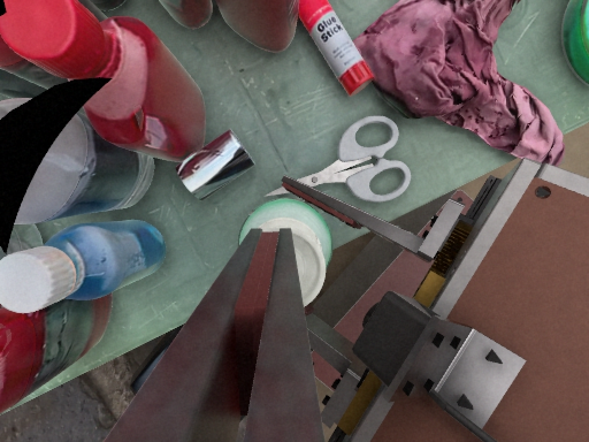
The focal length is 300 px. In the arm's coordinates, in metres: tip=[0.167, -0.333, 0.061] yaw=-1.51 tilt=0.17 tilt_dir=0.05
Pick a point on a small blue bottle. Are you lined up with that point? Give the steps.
Small blue bottle: at (111, 252)
Where the gripper would land: (273, 258)
Offset right in the picture ≈ -0.114 m
Offset up in the picture ≈ -0.017 m
Picture right, in the arm's axes = (cos(yaw), sin(yaw)) = (cos(-1.51), sin(-1.51)) = (0.061, -0.998)
Picture up, in the arm's axes = (-sin(yaw), cos(yaw)) = (0.998, 0.061)
Move = offset right × picture right + offset up × picture up = -0.114 × (0.061, -0.998) + (-0.017) × (0.998, 0.061) = (-0.024, 0.113) m
Target = tip + move = (0.167, -0.333) + (-0.024, 0.113) = (0.143, -0.220) m
Distance to move = √((-0.024)² + 0.113²) = 0.116 m
Lined up (within 0.02 m)? 0.116 ≥ 0.02, so no
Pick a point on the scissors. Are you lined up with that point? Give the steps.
Scissors: at (359, 153)
Where the gripper would land: (273, 258)
Offset right in the picture ≈ 0.065 m
Offset up in the picture ≈ 0.058 m
Picture right, in the arm's axes = (cos(yaw), sin(yaw)) = (cos(-1.51), sin(-1.51)) = (0.061, -0.998)
Picture up, in the arm's axes = (-sin(yaw), cos(yaw)) = (0.998, 0.061)
Move = offset right × picture right + offset up × picture up = 0.065 × (0.061, -0.998) + 0.058 × (0.998, 0.061) = (0.062, -0.061) m
Target = tip + move = (0.167, -0.333) + (0.062, -0.061) = (0.229, -0.394) m
Distance to move = √(0.062² + (-0.061)²) = 0.087 m
Lined up (within 0.02 m)? 0.087 ≥ 0.02, so no
